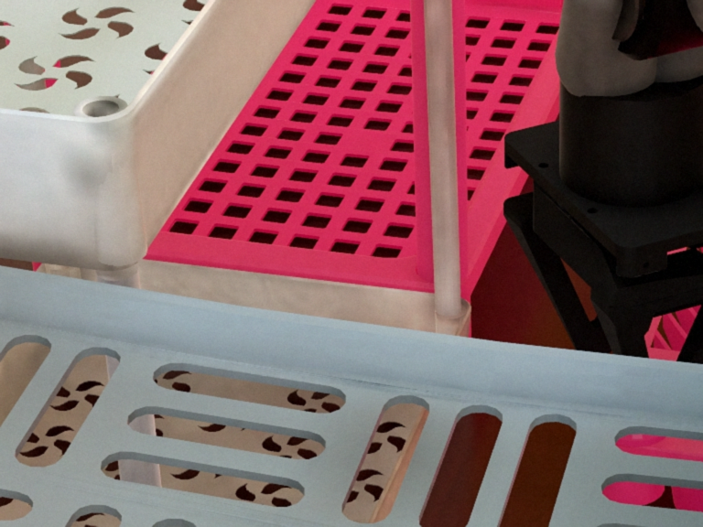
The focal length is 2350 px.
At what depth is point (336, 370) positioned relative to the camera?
61.9 cm

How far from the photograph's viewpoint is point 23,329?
0.635m

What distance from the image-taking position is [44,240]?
66.4 cm

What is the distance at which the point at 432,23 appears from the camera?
3.273ft

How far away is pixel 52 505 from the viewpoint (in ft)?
1.876

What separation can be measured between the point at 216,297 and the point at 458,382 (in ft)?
1.704

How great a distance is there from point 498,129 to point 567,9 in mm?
487

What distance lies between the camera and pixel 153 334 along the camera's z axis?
631mm

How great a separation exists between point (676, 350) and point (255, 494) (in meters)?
0.196

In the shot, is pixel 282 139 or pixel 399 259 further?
pixel 282 139

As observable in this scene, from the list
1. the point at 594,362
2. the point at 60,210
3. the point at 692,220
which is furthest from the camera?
the point at 692,220

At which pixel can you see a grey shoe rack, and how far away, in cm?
(231, 342), 62.7 cm

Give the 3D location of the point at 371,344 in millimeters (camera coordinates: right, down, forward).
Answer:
(5, 21, 619)

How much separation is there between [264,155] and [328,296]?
0.744ft

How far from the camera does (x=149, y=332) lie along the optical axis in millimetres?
631

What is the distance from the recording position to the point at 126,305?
2.082 feet

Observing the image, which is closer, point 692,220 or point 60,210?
point 60,210

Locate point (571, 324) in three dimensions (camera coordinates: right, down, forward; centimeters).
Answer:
(9.1, 2.5, 97.3)
